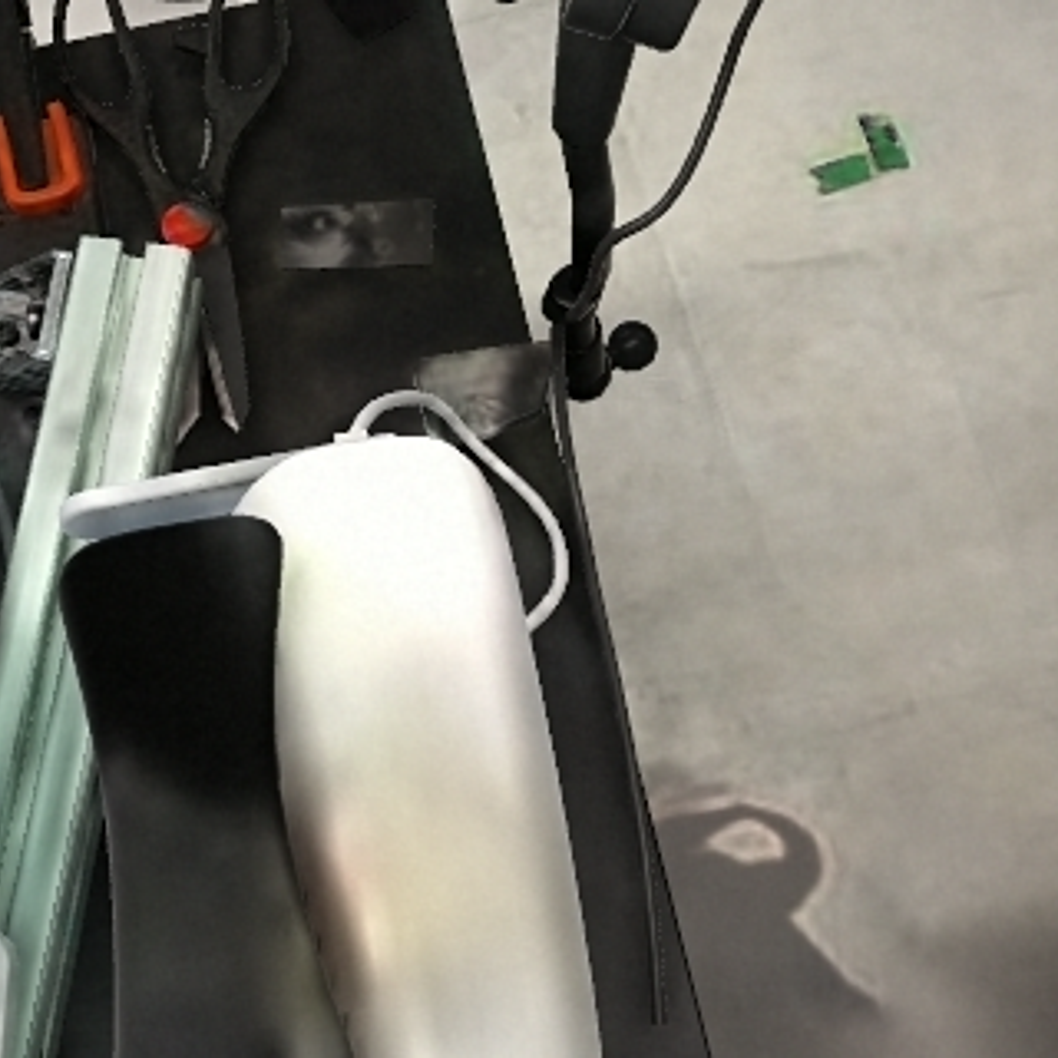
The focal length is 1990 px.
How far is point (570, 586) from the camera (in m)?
0.67
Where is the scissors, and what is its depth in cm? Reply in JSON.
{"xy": [206, 246], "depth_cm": 71.2}
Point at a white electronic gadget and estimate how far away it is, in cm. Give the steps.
Position in the image: (328, 881)
Edge pixels: (92, 751), (548, 720)
Span in pixels = sqrt((548 - 92)**2 + (751 - 720)**2) = 457 px
Real span ~ 11.4 cm
Depth = focal length * real span / span in pixels = 1990 * 11.4 / 457 = 49.6 cm
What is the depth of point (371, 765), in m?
0.48
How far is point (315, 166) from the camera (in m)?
0.73
